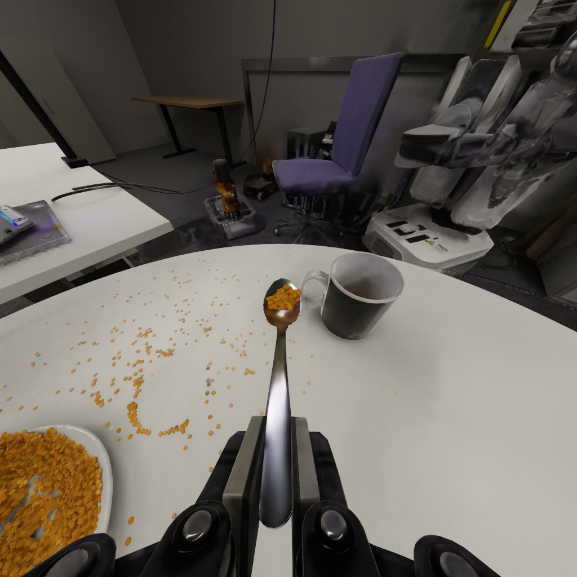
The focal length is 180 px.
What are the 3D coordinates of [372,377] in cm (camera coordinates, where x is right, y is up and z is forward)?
(11.2, -11.9, 24.0)

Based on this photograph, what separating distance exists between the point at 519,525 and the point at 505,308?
0.957 ft

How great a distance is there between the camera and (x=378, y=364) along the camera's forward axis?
0.825ft

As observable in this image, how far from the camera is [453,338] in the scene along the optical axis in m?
0.28

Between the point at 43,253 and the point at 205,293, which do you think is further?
the point at 43,253

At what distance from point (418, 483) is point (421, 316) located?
0.697ft

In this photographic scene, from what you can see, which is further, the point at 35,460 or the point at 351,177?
the point at 351,177

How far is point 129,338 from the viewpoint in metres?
0.27

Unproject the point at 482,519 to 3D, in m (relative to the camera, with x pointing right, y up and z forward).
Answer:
(0.175, -0.209, 0.163)

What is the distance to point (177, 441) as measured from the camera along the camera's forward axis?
19.6 cm

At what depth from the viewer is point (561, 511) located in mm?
167

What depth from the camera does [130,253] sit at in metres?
1.27

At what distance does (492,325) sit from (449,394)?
160 mm

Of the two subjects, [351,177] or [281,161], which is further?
[281,161]

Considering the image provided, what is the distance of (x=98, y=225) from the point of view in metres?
0.42

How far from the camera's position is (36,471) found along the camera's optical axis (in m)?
0.17

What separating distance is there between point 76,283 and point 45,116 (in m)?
0.73

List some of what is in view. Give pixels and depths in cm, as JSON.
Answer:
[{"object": "purple chair", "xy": [361, 87], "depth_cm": 103.1}, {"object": "spoon", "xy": [275, 508], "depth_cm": 5.4}]
